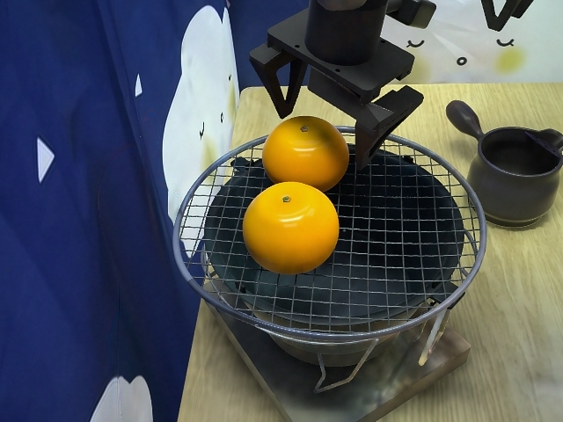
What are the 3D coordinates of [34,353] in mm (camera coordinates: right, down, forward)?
(-132, 77, 322)

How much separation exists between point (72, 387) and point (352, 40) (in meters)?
0.30

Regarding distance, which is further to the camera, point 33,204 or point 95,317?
point 95,317

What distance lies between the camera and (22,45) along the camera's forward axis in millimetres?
333

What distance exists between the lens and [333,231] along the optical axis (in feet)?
1.49

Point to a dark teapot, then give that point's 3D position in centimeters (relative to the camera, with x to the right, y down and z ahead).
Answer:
(504, 157), at (29.0, -6.9, 78.1)

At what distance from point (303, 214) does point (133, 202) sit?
0.606 feet

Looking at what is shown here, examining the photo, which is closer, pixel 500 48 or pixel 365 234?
pixel 365 234

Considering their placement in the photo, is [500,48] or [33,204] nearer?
[33,204]

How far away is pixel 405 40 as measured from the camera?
0.92 metres

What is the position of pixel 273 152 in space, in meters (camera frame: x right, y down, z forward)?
(-0.007, -0.050, 0.518)

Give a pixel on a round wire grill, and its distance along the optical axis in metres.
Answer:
(484,240), 0.485 metres

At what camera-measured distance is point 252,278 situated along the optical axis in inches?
23.75

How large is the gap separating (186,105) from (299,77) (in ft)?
0.74

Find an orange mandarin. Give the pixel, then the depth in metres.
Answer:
(288, 214), 0.443 metres

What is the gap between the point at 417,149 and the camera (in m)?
0.58

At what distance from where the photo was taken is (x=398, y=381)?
22.35 inches

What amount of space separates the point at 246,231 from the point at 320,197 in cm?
6.2

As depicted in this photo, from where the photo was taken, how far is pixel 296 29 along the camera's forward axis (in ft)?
1.56

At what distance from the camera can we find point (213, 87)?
2.612 ft
